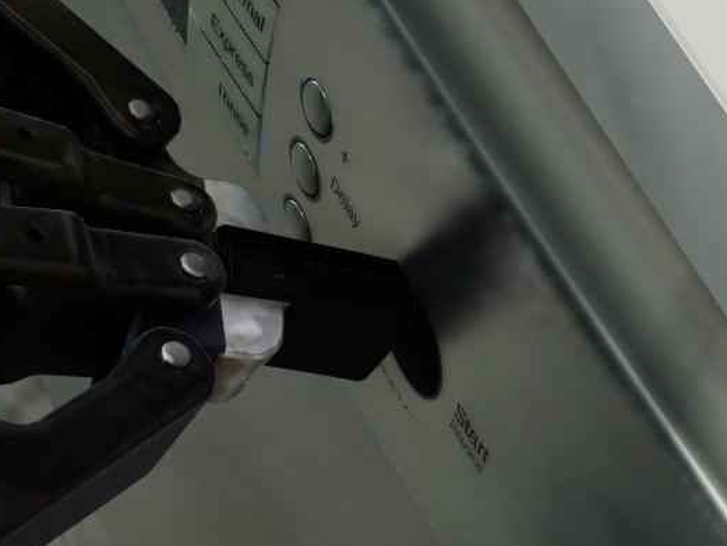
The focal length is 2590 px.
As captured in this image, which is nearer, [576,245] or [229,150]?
[576,245]

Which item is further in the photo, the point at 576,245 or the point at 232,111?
the point at 232,111

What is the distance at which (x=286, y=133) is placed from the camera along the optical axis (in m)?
0.474

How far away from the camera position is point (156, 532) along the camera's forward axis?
0.967 meters

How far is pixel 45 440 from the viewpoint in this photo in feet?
1.257

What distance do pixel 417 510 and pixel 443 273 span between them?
10.7 centimetres

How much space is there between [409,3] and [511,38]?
18 millimetres

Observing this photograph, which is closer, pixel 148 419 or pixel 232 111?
pixel 148 419

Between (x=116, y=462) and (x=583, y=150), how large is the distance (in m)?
0.089

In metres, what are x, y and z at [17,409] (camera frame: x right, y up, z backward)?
(-0.176, -0.070, -1.320)

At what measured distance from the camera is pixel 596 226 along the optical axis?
403 mm

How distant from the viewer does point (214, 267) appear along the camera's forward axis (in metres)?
0.419

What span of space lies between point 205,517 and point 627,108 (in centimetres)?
44.2

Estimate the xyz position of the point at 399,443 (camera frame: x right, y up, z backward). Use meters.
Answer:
(0.007, -0.031, -0.477)

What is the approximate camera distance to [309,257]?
435 mm

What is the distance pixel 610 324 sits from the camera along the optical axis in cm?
39.4

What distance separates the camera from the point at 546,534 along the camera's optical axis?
0.425 metres

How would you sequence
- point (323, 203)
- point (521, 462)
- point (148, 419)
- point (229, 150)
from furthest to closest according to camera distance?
point (229, 150)
point (323, 203)
point (521, 462)
point (148, 419)

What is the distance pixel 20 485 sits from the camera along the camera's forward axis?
1.235 feet

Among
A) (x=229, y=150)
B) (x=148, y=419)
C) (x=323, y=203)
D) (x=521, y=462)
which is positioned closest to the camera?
(x=148, y=419)

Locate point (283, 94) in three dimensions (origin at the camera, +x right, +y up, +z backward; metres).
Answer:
(-0.014, 0.032, -0.470)

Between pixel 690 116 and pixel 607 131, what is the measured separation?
33 mm

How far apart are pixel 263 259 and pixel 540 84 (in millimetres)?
55
